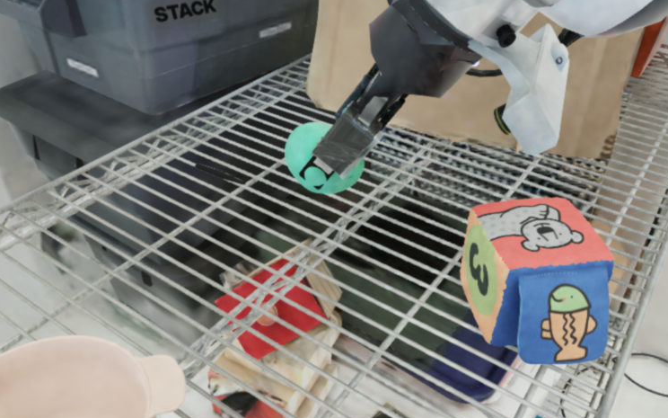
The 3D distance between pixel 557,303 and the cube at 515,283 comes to 0.030 meters.
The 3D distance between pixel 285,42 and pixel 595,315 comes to 0.820 meters.
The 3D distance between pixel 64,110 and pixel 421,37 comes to 0.827 meters.
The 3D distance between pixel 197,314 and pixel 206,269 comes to 0.126 meters.
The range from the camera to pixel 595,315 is 0.388 meters.
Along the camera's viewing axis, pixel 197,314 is 1.162 meters out.
